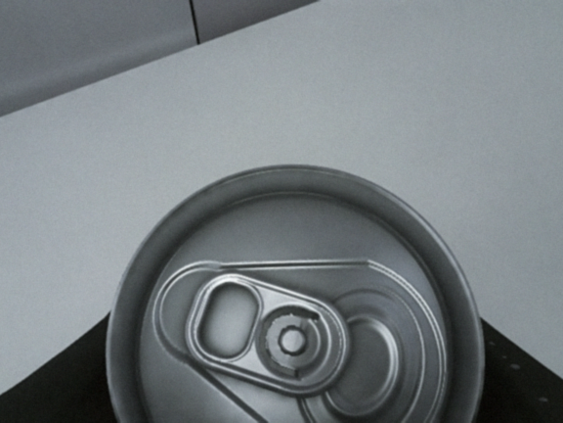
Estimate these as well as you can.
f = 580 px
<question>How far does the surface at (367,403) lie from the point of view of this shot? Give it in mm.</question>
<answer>In camera coordinates, the surface at (367,403) has a depth of 83 millimetres.</answer>
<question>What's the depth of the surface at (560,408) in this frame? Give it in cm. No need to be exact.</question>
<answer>From where the picture was taken, the surface at (560,408) is about 8 centimetres away.</answer>
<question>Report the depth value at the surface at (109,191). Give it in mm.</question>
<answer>The surface at (109,191) lies at roughly 243 millimetres from the camera.</answer>
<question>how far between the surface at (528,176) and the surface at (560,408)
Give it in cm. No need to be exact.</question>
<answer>The surface at (560,408) lies at a distance from the surface at (528,176) of about 18 centimetres.</answer>
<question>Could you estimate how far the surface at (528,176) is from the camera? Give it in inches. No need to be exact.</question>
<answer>In this image, the depth of the surface at (528,176) is roughly 10 inches.</answer>
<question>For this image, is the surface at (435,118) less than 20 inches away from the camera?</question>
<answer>Yes.</answer>
